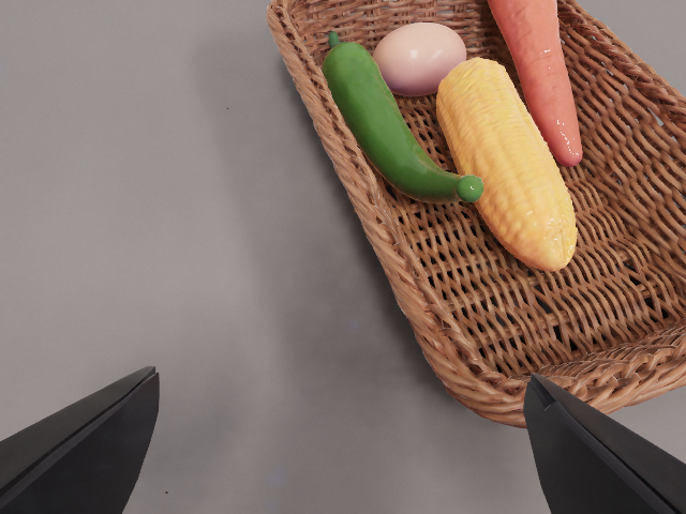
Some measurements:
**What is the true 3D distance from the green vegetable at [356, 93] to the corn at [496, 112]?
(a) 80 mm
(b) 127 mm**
(a)

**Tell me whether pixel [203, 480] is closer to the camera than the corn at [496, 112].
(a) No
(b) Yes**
(b)

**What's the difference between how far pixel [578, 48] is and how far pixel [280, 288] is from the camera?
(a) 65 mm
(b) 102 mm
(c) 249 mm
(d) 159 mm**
(a)

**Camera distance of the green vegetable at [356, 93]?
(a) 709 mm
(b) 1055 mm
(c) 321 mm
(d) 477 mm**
(c)

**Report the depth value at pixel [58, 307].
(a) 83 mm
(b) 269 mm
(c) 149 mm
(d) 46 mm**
(b)

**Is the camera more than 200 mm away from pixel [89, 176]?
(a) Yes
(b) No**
(a)

